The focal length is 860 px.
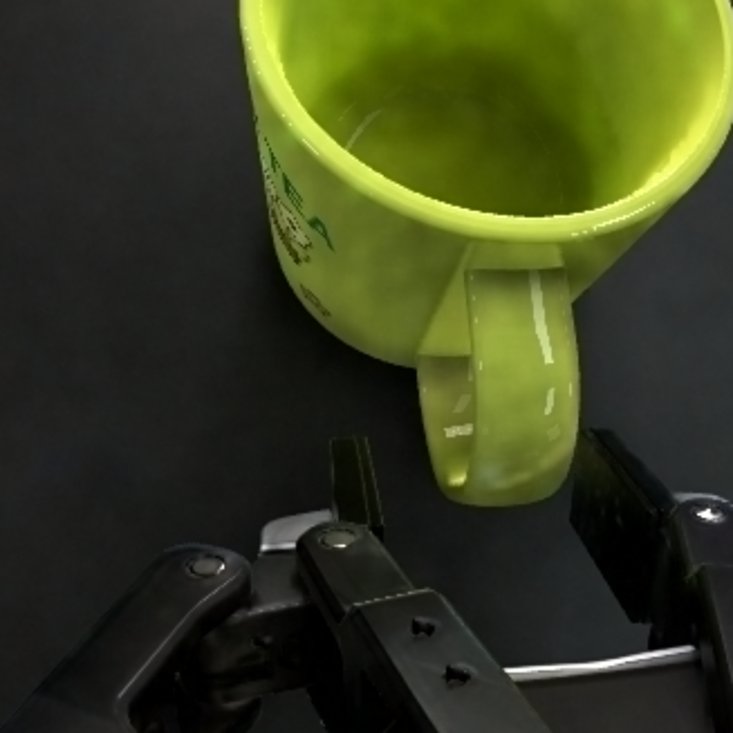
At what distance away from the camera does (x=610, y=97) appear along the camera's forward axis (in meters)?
0.182

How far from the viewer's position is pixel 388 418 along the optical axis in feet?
0.692

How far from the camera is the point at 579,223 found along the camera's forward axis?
123 millimetres

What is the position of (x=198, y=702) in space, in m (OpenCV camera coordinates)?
(-0.024, 0.049, 0.117)

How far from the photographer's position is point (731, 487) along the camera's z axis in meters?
0.213

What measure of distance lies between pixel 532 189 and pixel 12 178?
5.50 inches

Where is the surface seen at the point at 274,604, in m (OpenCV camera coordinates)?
(-0.012, 0.032, 0.114)

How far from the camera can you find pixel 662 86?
157mm

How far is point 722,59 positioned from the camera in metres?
0.132

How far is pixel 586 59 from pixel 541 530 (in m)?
0.112

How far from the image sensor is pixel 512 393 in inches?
5.21

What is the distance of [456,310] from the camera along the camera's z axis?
0.159 meters

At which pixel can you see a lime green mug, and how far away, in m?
[550,23], 0.184 m

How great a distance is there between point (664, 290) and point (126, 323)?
0.142 metres
